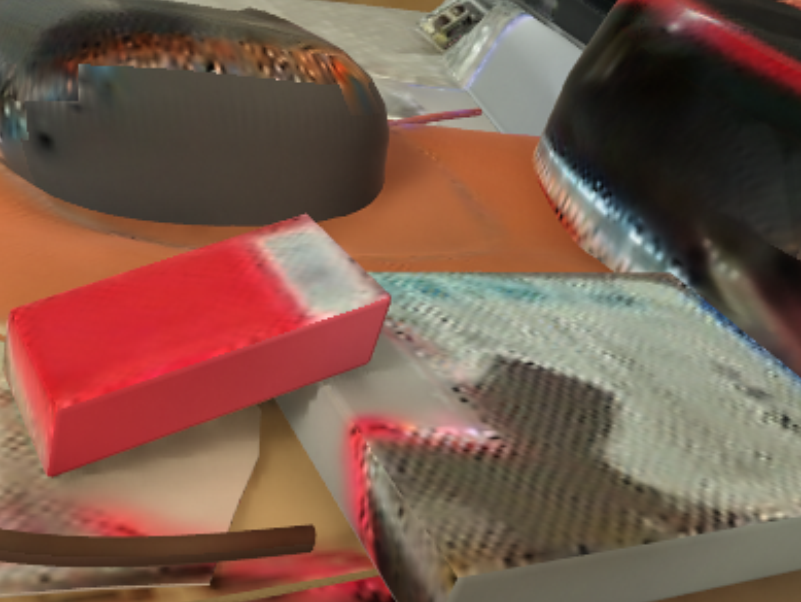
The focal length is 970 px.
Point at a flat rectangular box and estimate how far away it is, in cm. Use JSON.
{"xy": [505, 495], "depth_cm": 11.0}
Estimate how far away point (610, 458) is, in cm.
12.1
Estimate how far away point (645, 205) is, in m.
0.211
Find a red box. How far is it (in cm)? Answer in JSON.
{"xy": [79, 374], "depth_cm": 11.4}
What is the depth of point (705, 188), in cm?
19.9
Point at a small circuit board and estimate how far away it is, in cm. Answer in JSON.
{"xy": [468, 13], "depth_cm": 64.7}
